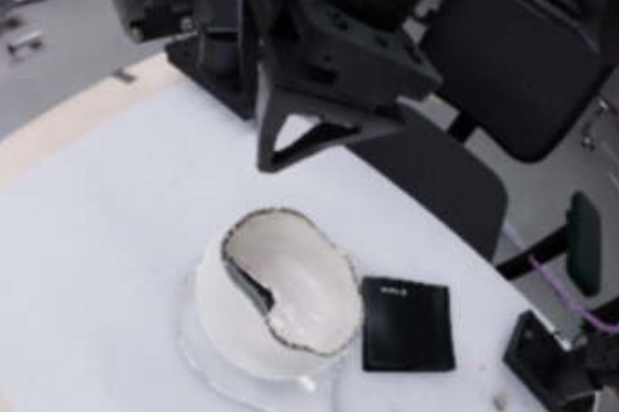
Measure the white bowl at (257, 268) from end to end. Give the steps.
True span ≈ 12.3 cm
Endpoints: (215, 235), (338, 358)
Span in pixels = √((338 - 215)² + (358 - 235)²) = 174 px
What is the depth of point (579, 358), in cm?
25.3
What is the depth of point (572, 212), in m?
0.466
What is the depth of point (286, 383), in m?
0.284
